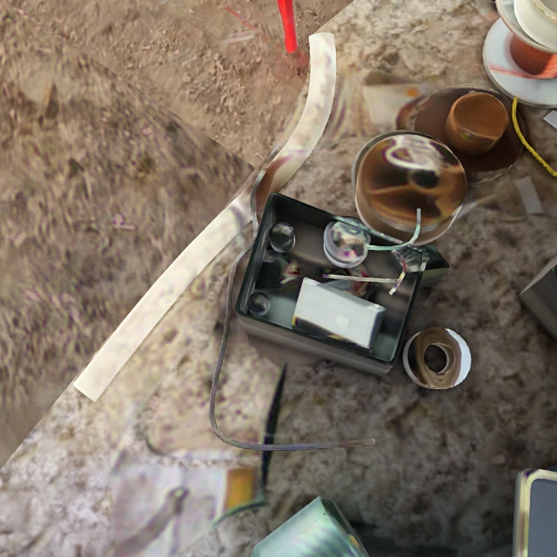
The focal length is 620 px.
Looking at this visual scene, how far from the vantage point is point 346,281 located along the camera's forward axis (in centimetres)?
54.7

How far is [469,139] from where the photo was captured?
58.9 cm

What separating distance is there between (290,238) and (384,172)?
3.99 inches

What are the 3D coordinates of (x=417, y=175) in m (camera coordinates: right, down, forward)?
(0.122, -0.091, 0.546)

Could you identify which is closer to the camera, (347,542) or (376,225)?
(347,542)

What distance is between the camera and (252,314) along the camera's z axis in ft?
1.78

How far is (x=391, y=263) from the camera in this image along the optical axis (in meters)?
0.55

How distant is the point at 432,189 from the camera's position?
0.54 m

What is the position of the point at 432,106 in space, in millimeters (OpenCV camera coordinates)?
(156, -173, 626)

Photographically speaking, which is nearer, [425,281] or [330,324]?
[330,324]

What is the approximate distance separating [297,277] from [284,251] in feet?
0.09

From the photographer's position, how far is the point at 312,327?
20.04 inches

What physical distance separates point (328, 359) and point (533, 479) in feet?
0.64

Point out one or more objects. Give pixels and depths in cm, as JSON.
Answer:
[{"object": "tape roll", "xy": [416, 371], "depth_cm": 52.6}, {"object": "copper wire spool", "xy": [526, 70], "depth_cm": 62.4}]

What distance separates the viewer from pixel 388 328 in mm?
532

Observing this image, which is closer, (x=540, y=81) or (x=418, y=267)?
(x=418, y=267)

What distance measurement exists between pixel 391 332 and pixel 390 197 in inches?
4.57

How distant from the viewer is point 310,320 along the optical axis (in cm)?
51.1
